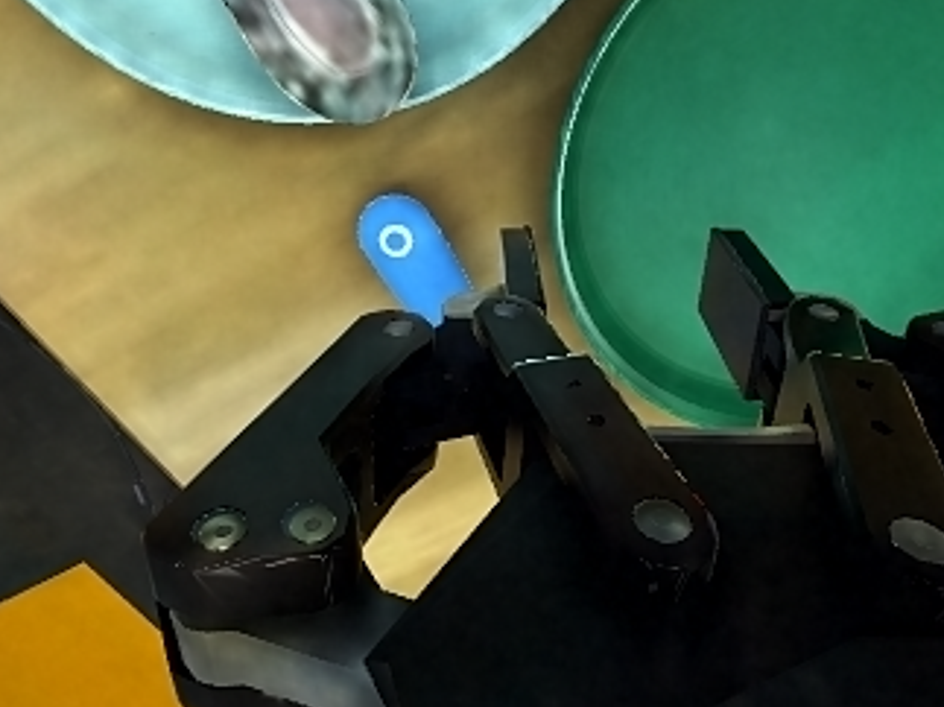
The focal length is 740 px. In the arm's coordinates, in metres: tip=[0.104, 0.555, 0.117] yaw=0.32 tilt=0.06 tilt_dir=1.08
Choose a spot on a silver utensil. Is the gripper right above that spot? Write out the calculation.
Silver utensil: at (363, 24)
Going straight down, the gripper lands at: (565, 180)
Gap right in the image ≈ -0.060 m
Gap up in the image ≈ 0.047 m
Image right, in the arm's axes = (cos(yaw), sin(yaw)) = (cos(0.32), sin(0.32)) = (0.949, 0.315)
Image up, in the arm's axes = (-sin(yaw), cos(yaw)) = (-0.315, 0.949)
Move = gap right × image right + gap up × image up = -0.060 × (0.949, 0.315) + 0.047 × (-0.315, 0.949) = (-0.072, 0.026) m
Target = tip + move = (0.104, 0.555) + (-0.072, 0.026) = (0.032, 0.581) m
Distance to move = √((-0.072)² + 0.026²) = 0.077 m
Lined up (within 0.02 m)? 0.077 ≥ 0.02, so no
